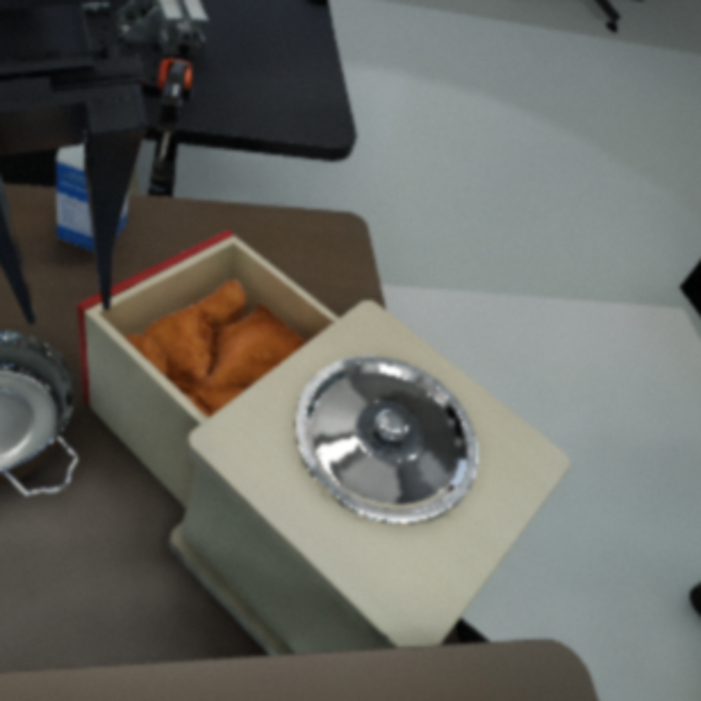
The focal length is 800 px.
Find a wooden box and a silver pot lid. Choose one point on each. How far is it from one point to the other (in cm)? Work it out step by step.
Wooden box: at (242, 504), depth ≈ 37.7 cm
Silver pot lid: at (378, 431), depth ≈ 40.4 cm
Gap across the image ≈ 7.1 cm
Depth gap = 40.4 − 37.7 = 2.7 cm
Distance = √(gap across the image² + depth gap²) = √(7.1² + 2.7²) = 7.6 cm
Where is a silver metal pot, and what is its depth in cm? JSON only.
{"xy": [17, 413], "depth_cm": 49.5}
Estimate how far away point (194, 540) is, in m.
0.450
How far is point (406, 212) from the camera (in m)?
1.851
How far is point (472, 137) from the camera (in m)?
2.139
